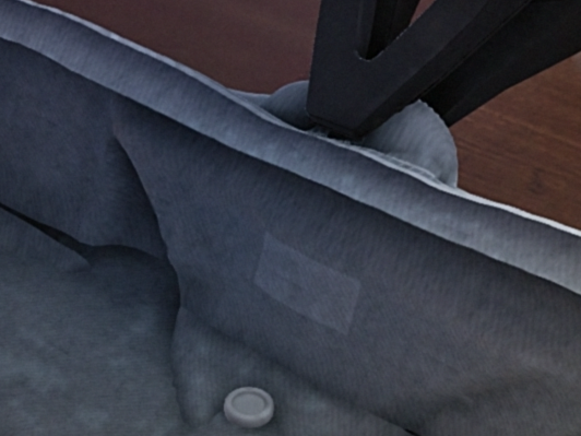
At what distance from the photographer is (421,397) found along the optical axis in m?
0.35

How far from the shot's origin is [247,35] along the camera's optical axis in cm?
56.2

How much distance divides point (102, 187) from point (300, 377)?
0.07 m

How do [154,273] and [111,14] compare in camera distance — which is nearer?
[154,273]

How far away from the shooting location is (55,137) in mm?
401

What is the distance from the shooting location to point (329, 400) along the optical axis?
0.36 metres

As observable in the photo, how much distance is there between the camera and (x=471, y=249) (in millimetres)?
345

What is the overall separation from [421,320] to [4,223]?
125 mm

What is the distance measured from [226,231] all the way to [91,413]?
0.168ft

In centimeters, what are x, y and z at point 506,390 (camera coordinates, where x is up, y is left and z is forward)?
(-3.6, -4.5, 34.0)

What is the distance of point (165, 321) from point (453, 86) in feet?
0.31

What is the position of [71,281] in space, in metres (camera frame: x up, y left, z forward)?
(-0.016, 0.054, 0.401)

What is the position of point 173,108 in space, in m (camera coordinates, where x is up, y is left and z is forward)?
(0.023, 0.025, 0.347)

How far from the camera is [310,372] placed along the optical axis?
365mm

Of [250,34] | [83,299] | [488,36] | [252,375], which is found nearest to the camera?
[488,36]

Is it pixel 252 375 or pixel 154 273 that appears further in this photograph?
pixel 154 273

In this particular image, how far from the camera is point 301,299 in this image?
0.36 metres

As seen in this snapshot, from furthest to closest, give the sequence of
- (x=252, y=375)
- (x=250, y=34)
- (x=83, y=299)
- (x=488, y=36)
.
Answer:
1. (x=250, y=34)
2. (x=83, y=299)
3. (x=252, y=375)
4. (x=488, y=36)

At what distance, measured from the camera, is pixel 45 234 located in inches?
16.14

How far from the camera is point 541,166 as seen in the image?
50.3 cm

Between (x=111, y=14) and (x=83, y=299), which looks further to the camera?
(x=111, y=14)

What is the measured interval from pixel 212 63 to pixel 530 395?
239 mm

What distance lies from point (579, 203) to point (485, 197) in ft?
0.09
